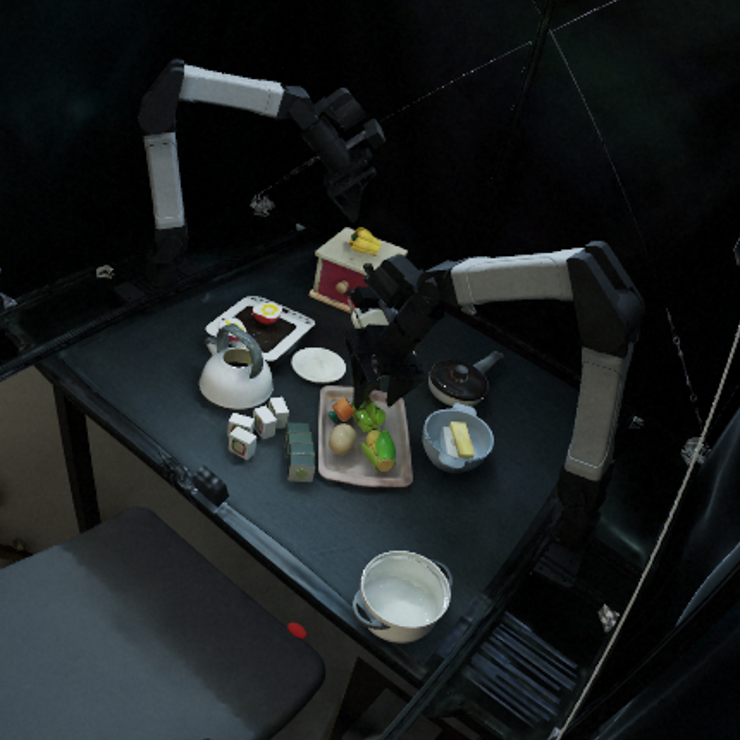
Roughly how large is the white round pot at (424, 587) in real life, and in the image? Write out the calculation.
Real size ≈ 11.4 cm
Edge pixels: (360, 581), (443, 613)
Size in pixels = √((443 - 360)² + (613 - 581)²) = 89 px
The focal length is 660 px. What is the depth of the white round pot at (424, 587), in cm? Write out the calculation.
Depth = focal length · real size / size in pixels = 660 · 11.4 / 89 = 84.5 cm
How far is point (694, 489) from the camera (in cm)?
114.2
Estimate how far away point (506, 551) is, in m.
0.96
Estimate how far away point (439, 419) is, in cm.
110.6
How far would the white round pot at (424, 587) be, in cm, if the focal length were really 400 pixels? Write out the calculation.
Depth = focal length · real size / size in pixels = 400 · 11.4 / 89 = 51.2 cm
